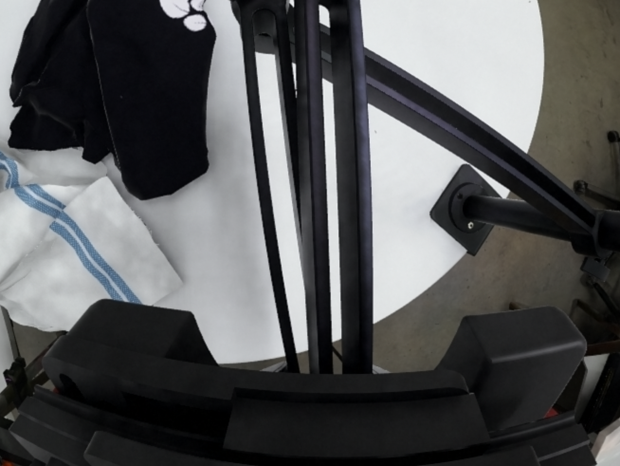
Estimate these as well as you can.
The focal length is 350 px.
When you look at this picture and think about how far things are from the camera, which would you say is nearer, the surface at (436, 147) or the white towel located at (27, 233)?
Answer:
The white towel located at (27, 233).
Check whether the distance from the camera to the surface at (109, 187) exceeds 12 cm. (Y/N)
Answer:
Y.
